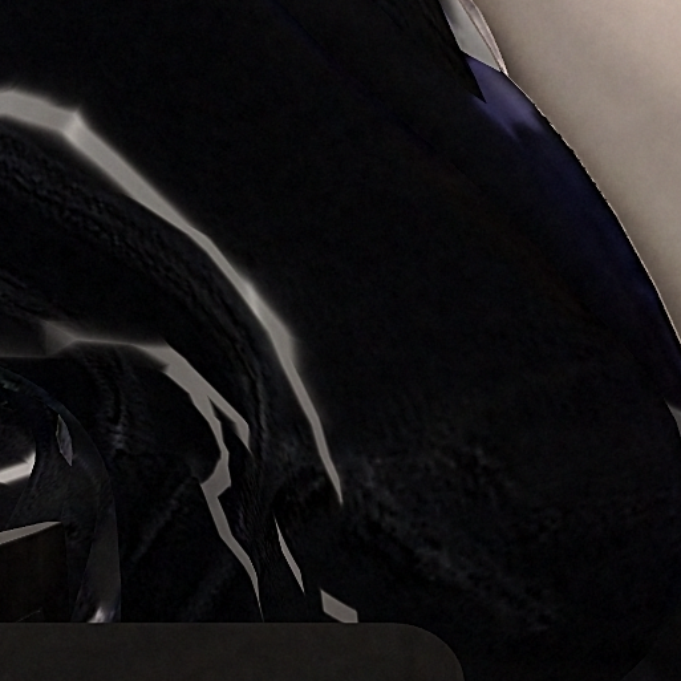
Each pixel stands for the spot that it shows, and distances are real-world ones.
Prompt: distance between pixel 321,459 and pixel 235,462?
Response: 1.3 centimetres

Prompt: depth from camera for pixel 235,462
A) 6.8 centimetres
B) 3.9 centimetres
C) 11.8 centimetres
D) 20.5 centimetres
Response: D) 20.5 centimetres

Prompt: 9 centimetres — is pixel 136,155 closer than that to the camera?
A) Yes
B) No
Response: B) No

